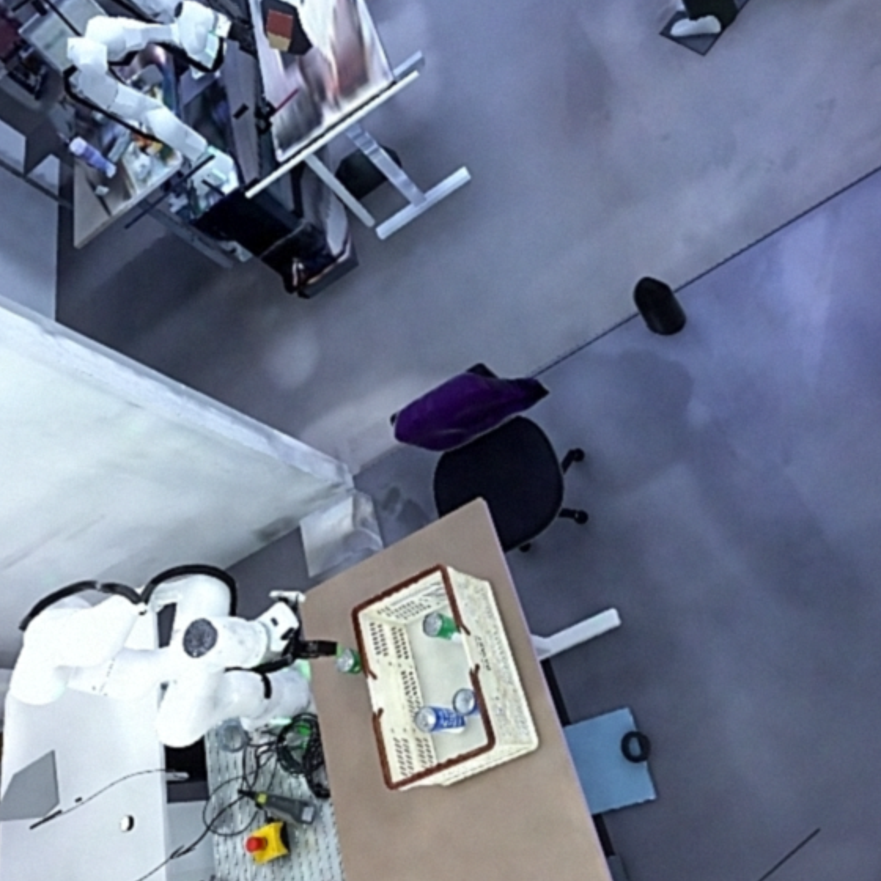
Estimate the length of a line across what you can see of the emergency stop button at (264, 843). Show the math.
Actual span ~ 9.8 cm
Opposite edges: (252, 852), (286, 829)
Apparent span = sqrt((286 - 252)**2 + (852 - 829)**2) = 41 px
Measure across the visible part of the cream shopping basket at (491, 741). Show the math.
Actual span ~ 44.0 cm
Opposite edges: (404, 580), (466, 776)
Apparent span = sqrt((466 - 404)**2 + (776 - 580)**2) = 206 px
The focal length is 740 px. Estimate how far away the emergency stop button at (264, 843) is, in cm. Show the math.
Distance = focal length * actual span / apparent span = 740 * 9.8 / 41 = 176.9 cm
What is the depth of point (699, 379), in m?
2.605
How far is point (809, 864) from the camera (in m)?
1.965
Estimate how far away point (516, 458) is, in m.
2.310
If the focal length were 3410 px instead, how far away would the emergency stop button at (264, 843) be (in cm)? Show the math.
Distance = focal length * actual span / apparent span = 3410 * 9.8 / 41 = 815.1 cm
